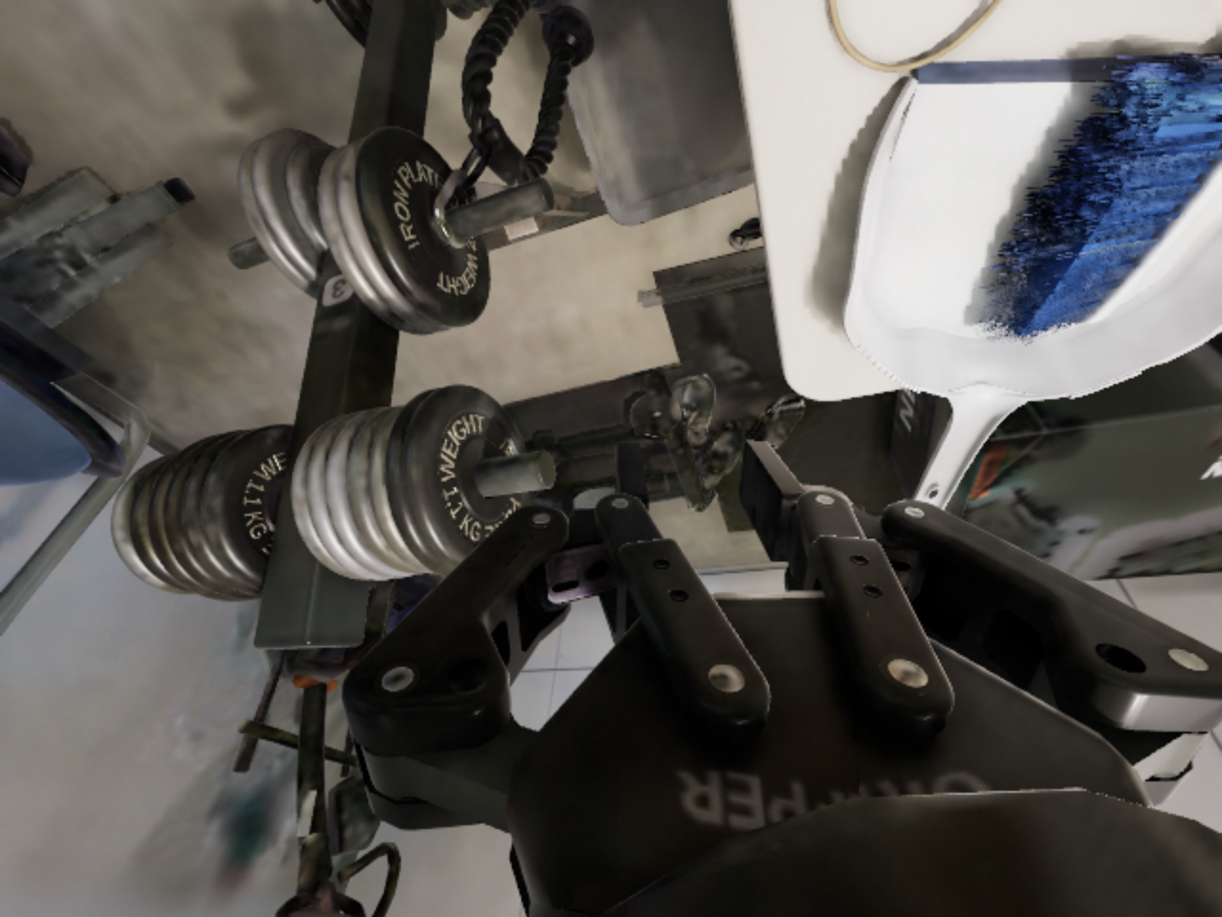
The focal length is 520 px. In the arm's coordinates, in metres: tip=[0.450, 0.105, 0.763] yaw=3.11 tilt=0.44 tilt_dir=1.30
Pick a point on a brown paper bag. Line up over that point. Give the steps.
Brown paper bag: pixel (898, 69)
Going straight down, the gripper lands at: (683, 8)
Gap right in the picture ≈ 0.112 m
Gap up in the picture ≈ 0.054 m (measured in the arm's xy plane; from this camera angle, the point appears below the landing spot)
Picture right, in the arm's axes = (cos(yaw), sin(yaw)) = (cos(3.11), sin(3.11)) = (-1.000, 0.032)
Picture up, in the arm's axes = (-sin(yaw), cos(yaw)) = (-0.032, -1.000)
Move = gap right * picture right + gap up * picture up = 0.112 * (-1.000, 0.032) + 0.054 * (-0.032, -1.000) = (-0.114, -0.050) m
Goal = tip + move = (0.450, 0.105) + (-0.114, -0.050) = (0.336, 0.055) m
Distance to move = sqrt((-0.114)^2 + (-0.050)^2) = 0.124 m
Lined up to begin with (within 0.02 m)? 0.124 >= 0.02, so no
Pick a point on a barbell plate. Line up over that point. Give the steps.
Barbell plate: pixel (398, 507)
Going straight down, the gripper lands at: (683, 8)
Gap right in the picture ≈ -0.152 m
Gap up in the picture ≈ -0.117 m
Picture right, in the arm's axes = (cos(yaw), sin(yaw)) = (cos(3.11), sin(3.11)) = (-1.000, 0.032)
Picture up, in the arm's axes = (-sin(yaw), cos(yaw)) = (-0.032, -1.000)
Move = gap right * picture right + gap up * picture up = -0.152 * (-1.000, 0.032) + (-0.117) * (-0.032, -1.000) = (0.156, 0.112) m
Goal = tip + move = (0.450, 0.105) + (0.156, 0.112) = (0.606, 0.217) m
Distance to move = sqrt(0.156^2 + 0.112^2) = 0.192 m
Lined up to begin with (within 0.02 m)? 0.192 >= 0.02, so no
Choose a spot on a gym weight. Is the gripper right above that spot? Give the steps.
Gym weight: pixel (443, 274)
Going straight down, the gripper lands at: (683, 8)
Gap right in the picture ≈ -0.197 m
Gap up in the picture ≈ -0.110 m
Picture right, in the arm's axes = (cos(yaw), sin(yaw)) = (cos(3.11), sin(3.11)) = (-1.000, 0.032)
Picture up, in the arm's axes = (-sin(yaw), cos(yaw)) = (-0.032, -1.000)
Move = gap right * picture right + gap up * picture up = -0.197 * (-1.000, 0.032) + (-0.110) * (-0.032, -1.000) = (0.201, 0.104) m
Goal = tip + move = (0.450, 0.105) + (0.201, 0.104) = (0.651, 0.209) m
Distance to move = sqrt(0.201^2 + 0.104^2) = 0.226 m
Lined up (within 0.02 m)? 0.226 >= 0.02, so no
